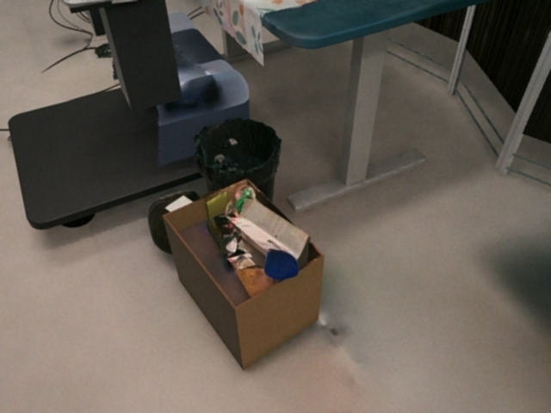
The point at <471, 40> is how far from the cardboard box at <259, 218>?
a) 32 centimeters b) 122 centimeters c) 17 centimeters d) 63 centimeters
b
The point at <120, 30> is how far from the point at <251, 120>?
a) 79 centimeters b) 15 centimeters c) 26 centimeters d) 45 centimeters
d
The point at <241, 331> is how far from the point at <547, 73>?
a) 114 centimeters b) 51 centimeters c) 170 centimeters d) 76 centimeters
a
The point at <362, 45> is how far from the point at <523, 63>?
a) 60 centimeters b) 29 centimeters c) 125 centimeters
a
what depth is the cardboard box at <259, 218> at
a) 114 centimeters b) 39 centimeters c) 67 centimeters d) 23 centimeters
a
